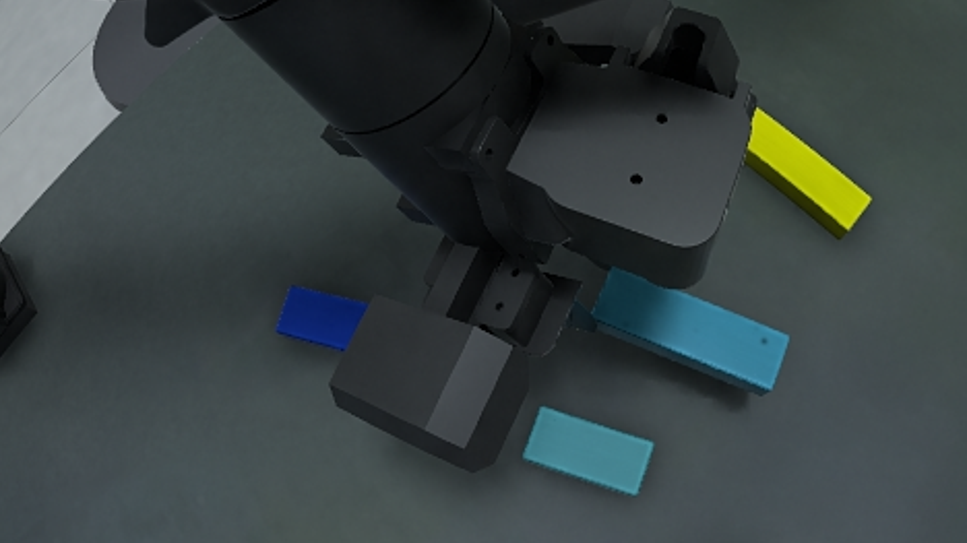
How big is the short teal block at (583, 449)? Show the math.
True size ≈ 5.6 cm
Edges: (531, 432), (646, 470)
Apparent size = √((646 − 531)² + (470 − 432)²) = 121 px
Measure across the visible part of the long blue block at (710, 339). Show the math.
True size ≈ 8.4 cm
Edges: (599, 294), (778, 367)
Apparent size = √((778 − 599)² + (367 − 294)²) = 193 px
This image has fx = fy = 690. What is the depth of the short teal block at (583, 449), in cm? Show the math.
Distance = focal length × true size / apparent size = 690 × 5.6 / 121 = 31.9 cm
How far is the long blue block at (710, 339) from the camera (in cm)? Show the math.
Distance = focal length × true size / apparent size = 690 × 8.4 / 193 = 30.0 cm
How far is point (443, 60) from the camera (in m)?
0.158
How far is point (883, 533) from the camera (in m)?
0.286
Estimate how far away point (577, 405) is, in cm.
32.6
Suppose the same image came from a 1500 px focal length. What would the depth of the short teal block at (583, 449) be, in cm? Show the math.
Distance = focal length × true size / apparent size = 1500 × 5.6 / 121 = 69.4 cm
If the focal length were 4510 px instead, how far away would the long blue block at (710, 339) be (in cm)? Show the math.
Distance = focal length × true size / apparent size = 4510 × 8.4 / 193 = 196.3 cm
